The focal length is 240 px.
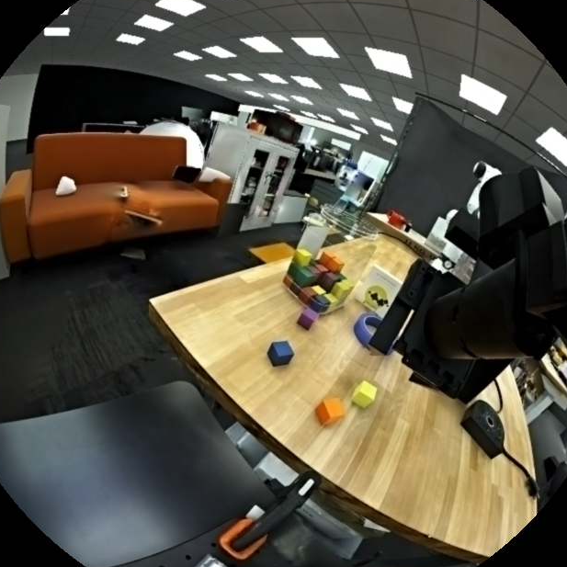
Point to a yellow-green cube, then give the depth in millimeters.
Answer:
(369, 392), 300 millimeters

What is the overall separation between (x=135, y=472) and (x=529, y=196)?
36.6cm

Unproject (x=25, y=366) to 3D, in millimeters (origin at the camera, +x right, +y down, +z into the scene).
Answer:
(-1177, 384, 575)

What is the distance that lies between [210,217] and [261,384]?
1.82 m

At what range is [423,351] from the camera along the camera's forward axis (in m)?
0.18

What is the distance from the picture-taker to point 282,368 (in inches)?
12.77

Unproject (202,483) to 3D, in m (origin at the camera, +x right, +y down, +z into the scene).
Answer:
(-0.073, 0.183, 0.155)

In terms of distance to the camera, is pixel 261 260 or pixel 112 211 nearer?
pixel 112 211

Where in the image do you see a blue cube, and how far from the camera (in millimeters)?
[278, 353], 311 millimeters

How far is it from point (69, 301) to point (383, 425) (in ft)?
5.06

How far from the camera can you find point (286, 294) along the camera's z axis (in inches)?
19.09

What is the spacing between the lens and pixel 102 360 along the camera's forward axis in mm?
844

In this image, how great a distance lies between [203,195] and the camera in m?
1.84

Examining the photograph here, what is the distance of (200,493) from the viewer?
147 millimetres

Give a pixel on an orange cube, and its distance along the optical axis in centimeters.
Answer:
(329, 415), 25.1 centimeters

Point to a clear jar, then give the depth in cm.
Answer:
(330, 259), 41.2 cm

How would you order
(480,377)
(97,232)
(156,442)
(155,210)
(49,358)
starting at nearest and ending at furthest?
(156,442) → (480,377) → (49,358) → (97,232) → (155,210)

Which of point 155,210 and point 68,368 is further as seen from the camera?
point 155,210

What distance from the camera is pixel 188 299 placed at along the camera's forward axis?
0.37 metres

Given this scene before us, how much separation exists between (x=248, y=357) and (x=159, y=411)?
14.6 centimetres

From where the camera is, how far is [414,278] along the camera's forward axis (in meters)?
0.21
